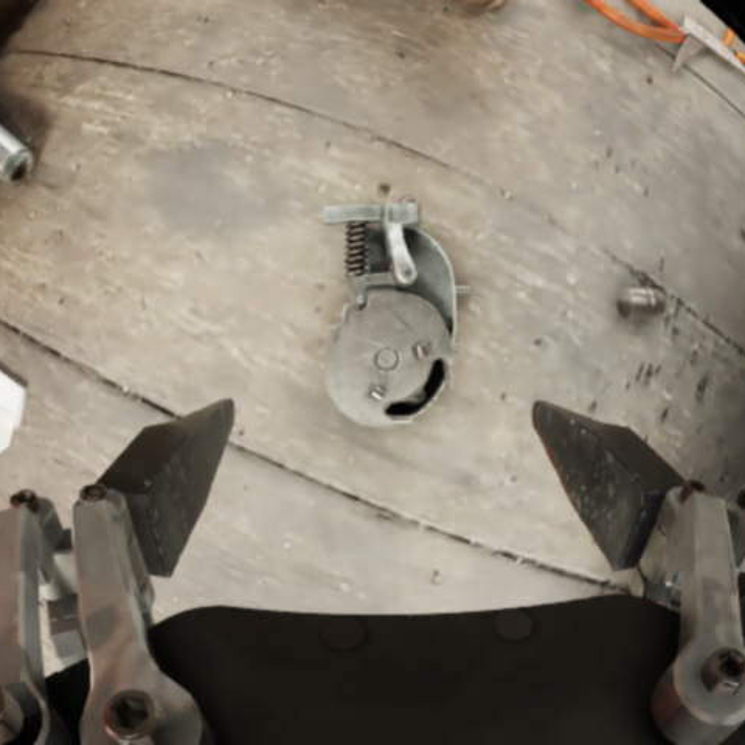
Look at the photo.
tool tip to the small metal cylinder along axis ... 8.3 cm
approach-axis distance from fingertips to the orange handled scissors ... 14.8 cm
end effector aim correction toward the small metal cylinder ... 14.6 cm right / 2.1 cm up
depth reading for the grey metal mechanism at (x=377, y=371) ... 18.8 cm
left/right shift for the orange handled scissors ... 26.2 cm right
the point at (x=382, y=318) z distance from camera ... 18.4 cm
